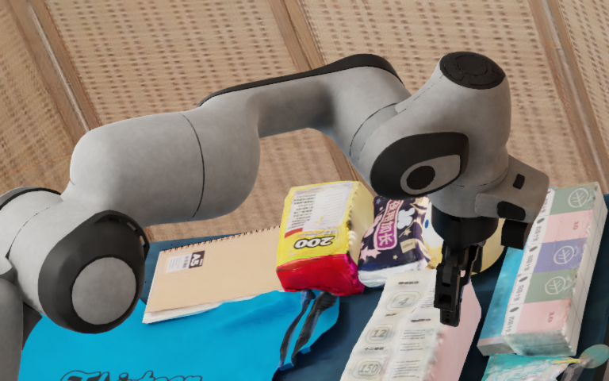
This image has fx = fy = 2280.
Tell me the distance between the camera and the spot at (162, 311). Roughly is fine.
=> 10 ft
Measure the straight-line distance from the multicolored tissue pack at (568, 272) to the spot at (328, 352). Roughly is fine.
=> 1 ft
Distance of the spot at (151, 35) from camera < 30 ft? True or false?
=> true
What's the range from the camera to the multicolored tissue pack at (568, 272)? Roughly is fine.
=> 9 ft
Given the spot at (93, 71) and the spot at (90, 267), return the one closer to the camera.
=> the spot at (90, 267)
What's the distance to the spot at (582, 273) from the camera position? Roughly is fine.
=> 9 ft
